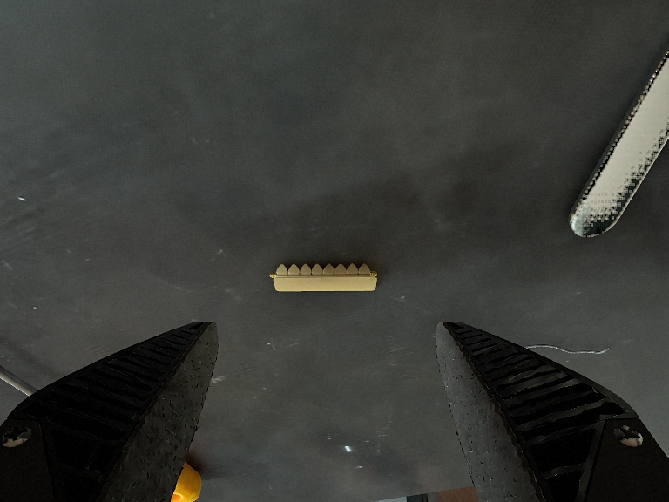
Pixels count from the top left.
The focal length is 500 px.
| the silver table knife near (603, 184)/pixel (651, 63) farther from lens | the silver table knife near (603, 184) |
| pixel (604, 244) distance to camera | 15.9 centimeters |
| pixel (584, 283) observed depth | 17.2 centimeters |
